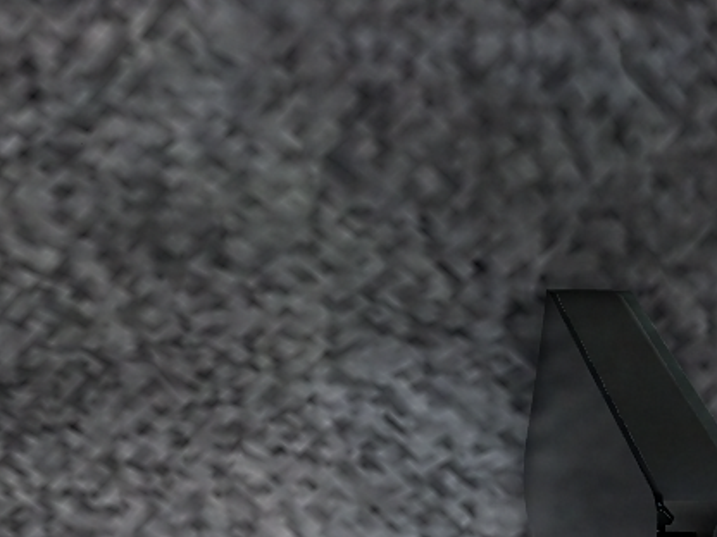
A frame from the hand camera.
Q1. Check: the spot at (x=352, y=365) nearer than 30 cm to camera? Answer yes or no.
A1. yes

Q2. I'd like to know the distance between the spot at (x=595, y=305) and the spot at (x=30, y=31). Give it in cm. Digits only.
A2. 5.0

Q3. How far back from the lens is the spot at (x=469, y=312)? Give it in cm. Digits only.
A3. 12.4

